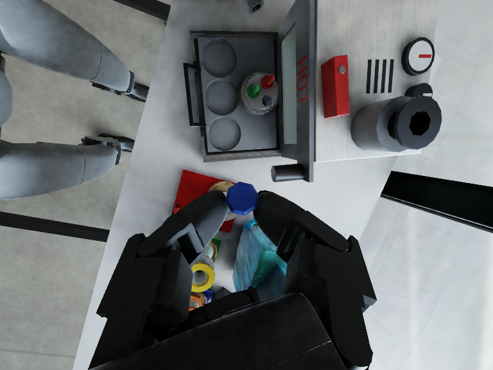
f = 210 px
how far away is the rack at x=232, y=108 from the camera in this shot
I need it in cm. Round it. 27 cm
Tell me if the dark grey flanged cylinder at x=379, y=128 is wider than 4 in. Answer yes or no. no
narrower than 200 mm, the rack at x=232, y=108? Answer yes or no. yes
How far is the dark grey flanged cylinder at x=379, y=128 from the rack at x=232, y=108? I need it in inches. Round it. 7 in
